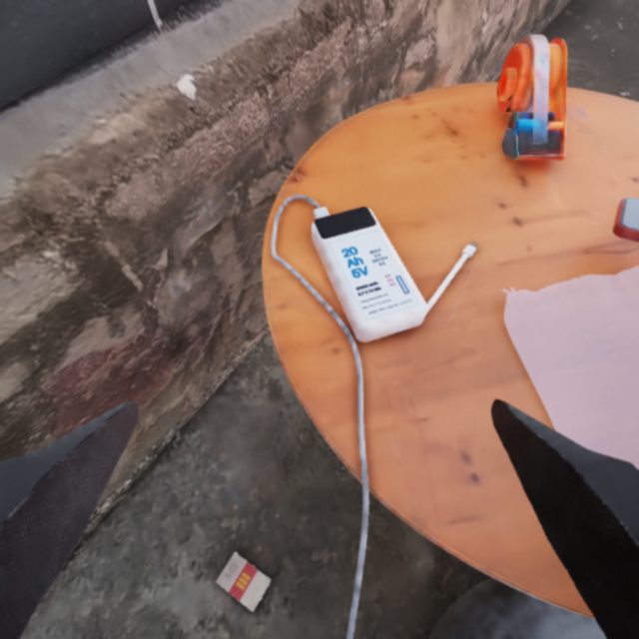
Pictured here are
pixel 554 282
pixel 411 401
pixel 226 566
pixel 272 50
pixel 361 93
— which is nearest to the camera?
pixel 411 401

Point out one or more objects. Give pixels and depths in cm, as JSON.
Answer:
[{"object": "small red white pack", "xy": [243, 581], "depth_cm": 76.0}, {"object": "orange tape dispenser", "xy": [538, 64], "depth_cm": 49.1}, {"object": "light grey charging cable", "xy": [361, 449], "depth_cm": 33.3}, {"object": "white power bank", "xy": [375, 285], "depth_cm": 39.0}]

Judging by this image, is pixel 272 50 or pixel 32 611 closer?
pixel 32 611

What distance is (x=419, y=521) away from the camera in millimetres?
309

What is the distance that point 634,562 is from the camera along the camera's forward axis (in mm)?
63

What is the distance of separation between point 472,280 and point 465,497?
0.713 feet

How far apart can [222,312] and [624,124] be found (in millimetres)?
736

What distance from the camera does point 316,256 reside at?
17.70 inches

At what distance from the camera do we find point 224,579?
762 mm

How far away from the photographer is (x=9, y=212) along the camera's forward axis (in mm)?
469

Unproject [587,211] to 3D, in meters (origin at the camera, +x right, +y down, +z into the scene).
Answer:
(0.316, -0.128, 0.479)

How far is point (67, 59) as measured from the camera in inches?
20.31

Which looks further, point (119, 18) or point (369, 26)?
point (369, 26)

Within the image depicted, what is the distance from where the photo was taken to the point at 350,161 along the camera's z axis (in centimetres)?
53.4

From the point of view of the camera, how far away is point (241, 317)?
0.92 metres

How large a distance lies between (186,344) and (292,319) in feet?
1.52

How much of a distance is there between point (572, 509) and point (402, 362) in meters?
0.30

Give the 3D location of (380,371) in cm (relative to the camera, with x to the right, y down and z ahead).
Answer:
(5.7, 4.8, 37.5)
